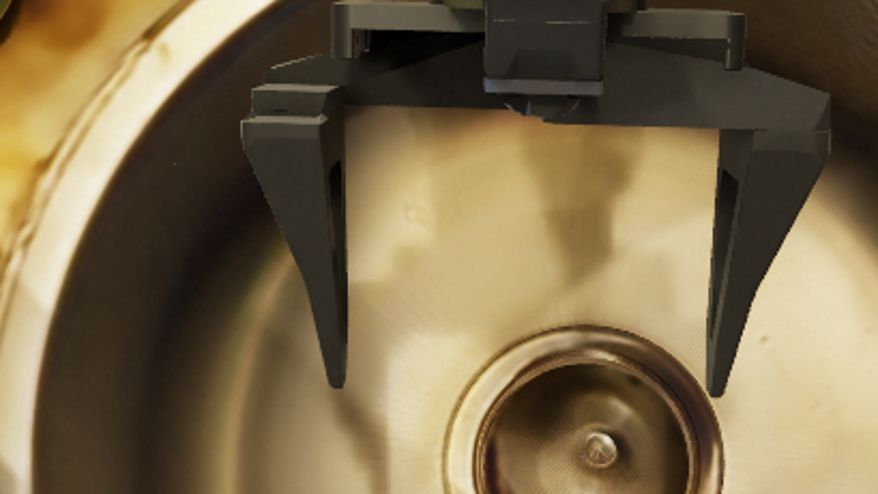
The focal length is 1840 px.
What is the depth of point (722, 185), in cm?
50.6
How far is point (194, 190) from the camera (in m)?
0.655
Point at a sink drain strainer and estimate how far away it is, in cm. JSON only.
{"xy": [595, 488], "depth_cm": 73.1}
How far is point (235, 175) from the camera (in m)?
0.685
